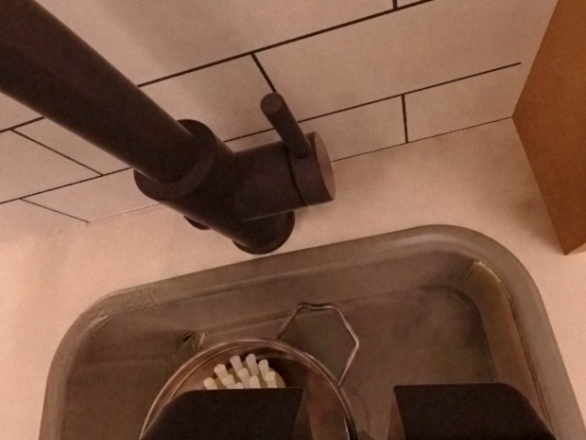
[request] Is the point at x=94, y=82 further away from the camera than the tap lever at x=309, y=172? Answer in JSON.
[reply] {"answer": false}
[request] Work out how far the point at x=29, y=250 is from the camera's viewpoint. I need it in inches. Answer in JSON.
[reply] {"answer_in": 9.4}
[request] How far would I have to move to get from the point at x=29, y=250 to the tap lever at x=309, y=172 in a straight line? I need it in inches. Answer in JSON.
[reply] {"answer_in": 8.0}
